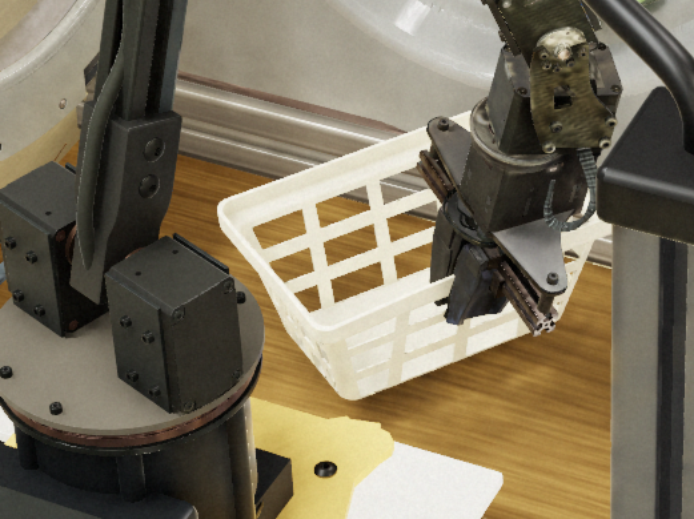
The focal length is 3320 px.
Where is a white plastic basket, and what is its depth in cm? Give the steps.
Location: (369, 332)
Opposite edges: (317, 165), (423, 373)
Size in the image = sqrt((423 - 317)^2 + (373 - 165)^2) = 233 px
Physical size ≈ 10.1 cm
Depth = focal length * physical size / size in the image = 3320 * 10.1 / 233 = 143.9 cm
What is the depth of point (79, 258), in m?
1.147
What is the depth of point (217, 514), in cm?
118.8
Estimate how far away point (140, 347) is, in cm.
113.4
